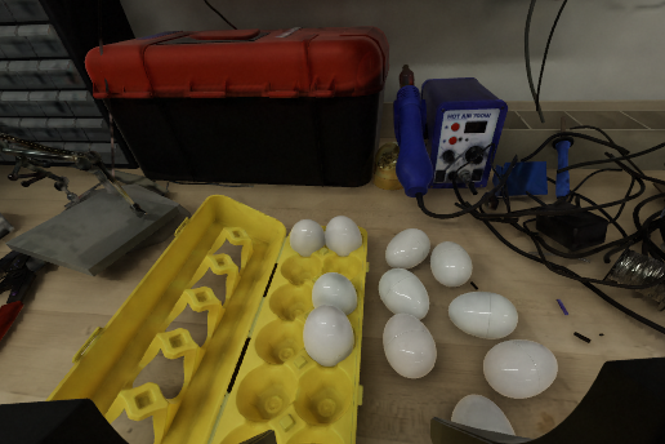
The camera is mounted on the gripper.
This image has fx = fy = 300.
The white egg seen at <333, 343>: still ahead of the fingertips after they advance 16 cm in the direction they face? Return a boolean.
Answer: False
Operator check: the white egg seen at <333, 343> left or right of TCP? Tell me briefly.
Answer: I'd say left.
pointing line of jaws within 5 cm of the surface at <186, 342>
Return a boolean.
Answer: False
How far does the hand have to reach forward to get level with the surface at <178, 405>? No need to be exact. Tell me briefly.
Answer: 9 cm or so.
Tell me how far into the scene the surface at <407, 320> sits, measured from the camera. No need to be exact. Tell me briefly.
Answer: Depth: 27 cm.
Estimate the distance from the camera to the surface at <186, 342>. No need to be exact. Tell me briefly.
Answer: Its depth is about 25 cm.
Which way is the surface at <178, 405> from the gripper, left or right? Tell me briefly.
Answer: That's left.
